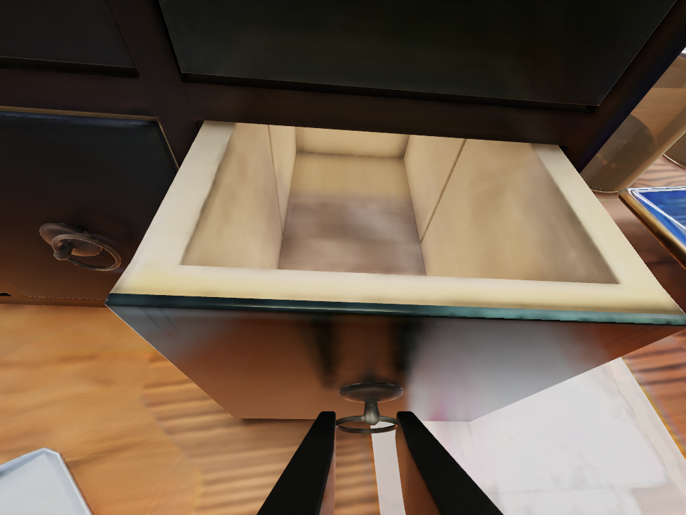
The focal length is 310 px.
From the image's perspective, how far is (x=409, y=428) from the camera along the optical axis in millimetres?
74

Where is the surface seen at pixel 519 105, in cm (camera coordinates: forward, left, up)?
(6.7, -3.9, 3.3)

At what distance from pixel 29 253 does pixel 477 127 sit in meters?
0.15

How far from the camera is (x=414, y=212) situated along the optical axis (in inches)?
6.93

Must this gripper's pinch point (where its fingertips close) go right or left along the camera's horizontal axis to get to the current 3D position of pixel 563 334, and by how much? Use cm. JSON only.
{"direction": "right", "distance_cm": 3.1}

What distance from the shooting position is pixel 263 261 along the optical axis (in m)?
0.11

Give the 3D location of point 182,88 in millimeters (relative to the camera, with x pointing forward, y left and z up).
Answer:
(64, 34, 36)

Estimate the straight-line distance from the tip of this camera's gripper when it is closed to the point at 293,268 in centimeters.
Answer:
8.0

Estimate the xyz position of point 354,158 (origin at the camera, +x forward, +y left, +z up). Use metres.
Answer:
(0.203, -0.008, 0.066)

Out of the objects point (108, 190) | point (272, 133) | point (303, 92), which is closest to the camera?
point (303, 92)

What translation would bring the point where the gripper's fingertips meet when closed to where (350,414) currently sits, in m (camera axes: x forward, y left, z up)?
(0.019, 0.002, -0.006)

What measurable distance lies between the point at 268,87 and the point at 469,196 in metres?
0.08

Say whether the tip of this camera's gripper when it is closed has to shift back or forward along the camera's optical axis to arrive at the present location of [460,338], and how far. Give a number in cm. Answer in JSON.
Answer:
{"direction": "back", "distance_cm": 3.3}

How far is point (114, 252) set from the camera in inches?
3.83

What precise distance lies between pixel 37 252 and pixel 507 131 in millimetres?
153

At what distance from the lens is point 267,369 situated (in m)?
0.07

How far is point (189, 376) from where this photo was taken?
2.74 inches

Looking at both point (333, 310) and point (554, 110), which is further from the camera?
point (554, 110)

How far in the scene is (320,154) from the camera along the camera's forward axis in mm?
203

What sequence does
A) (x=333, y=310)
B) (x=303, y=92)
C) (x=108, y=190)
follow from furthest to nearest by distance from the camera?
(x=108, y=190) > (x=303, y=92) > (x=333, y=310)

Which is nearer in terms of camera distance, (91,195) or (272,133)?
(91,195)

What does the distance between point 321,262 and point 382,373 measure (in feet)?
0.29

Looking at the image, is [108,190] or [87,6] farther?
[108,190]

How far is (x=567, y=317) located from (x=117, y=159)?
10.2cm

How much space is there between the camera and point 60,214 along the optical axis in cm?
9.3

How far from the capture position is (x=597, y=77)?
0.06 metres

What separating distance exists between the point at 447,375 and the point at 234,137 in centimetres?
7.3
